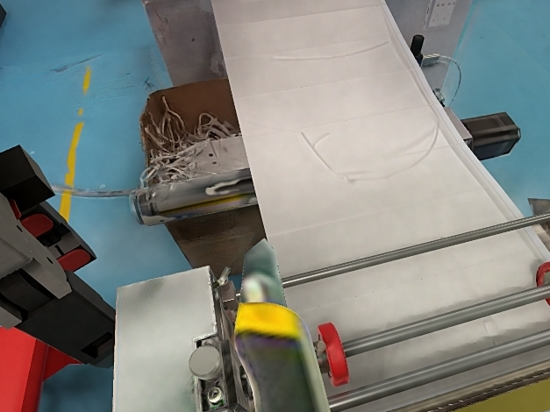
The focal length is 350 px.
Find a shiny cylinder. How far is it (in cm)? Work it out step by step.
Pixel: (172, 196)
Edges: (188, 178), (196, 216)
Size in the image = √((196 − 188)² + (216 − 178)²) = 39 px
True size ≈ 7.6 cm
Depth = focal length × true size ÷ size in the image = 350 × 7.6 ÷ 39 = 68.2 cm
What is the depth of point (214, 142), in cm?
107.6
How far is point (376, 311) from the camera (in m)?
0.34
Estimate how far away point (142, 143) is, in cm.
86.3
